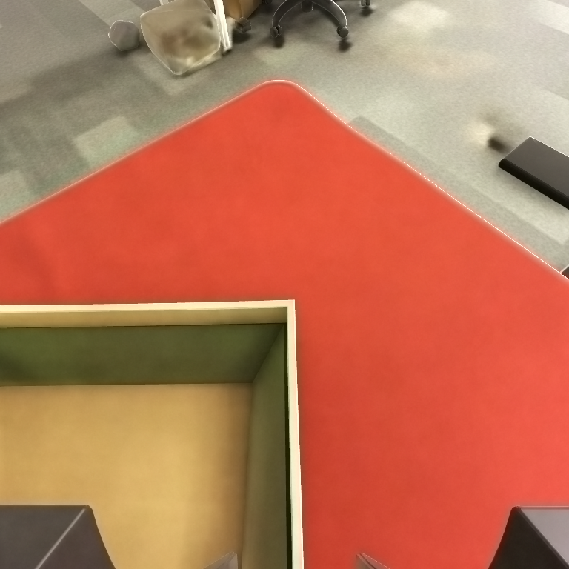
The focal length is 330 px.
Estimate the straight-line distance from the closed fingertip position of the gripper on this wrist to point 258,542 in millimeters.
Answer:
66

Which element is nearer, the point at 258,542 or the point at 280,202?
the point at 258,542

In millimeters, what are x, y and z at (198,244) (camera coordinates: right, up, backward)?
(-80, 37, -304)

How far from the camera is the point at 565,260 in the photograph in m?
1.120

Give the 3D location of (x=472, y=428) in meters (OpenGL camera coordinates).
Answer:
(0.127, -0.097, -0.222)

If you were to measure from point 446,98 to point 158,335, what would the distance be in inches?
71.37

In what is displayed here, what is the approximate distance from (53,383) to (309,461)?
7.65 inches

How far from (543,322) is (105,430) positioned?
1.092ft

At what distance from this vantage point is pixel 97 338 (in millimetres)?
221

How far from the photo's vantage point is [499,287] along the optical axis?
26.8cm

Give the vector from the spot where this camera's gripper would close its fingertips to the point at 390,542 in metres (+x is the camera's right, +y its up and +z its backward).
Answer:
(0.059, -0.047, -0.070)

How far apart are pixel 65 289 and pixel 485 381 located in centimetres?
34.8

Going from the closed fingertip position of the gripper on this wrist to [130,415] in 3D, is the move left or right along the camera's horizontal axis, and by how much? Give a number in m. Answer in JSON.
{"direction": "left", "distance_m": 0.113}

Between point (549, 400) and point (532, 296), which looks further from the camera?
point (532, 296)

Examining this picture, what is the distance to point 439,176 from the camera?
132.3 centimetres

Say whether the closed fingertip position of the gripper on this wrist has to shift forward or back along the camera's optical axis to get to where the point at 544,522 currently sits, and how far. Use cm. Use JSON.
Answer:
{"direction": "back", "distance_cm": 8.7}

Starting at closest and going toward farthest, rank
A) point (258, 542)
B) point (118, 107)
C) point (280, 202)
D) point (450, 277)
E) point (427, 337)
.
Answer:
point (258, 542) → point (427, 337) → point (450, 277) → point (280, 202) → point (118, 107)

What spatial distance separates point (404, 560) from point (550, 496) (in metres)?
0.099

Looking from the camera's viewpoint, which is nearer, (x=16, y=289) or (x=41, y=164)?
(x=16, y=289)

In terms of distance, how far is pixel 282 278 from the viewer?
28.3cm

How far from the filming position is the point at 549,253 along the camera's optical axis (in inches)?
44.68

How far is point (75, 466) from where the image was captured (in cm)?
21.8

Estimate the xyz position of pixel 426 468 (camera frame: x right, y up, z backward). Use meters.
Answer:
(0.092, -0.119, -0.213)

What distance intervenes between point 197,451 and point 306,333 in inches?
4.41

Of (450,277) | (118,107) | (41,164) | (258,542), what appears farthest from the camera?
(118,107)

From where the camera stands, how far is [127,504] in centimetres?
20.7

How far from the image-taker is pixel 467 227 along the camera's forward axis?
29.7 cm
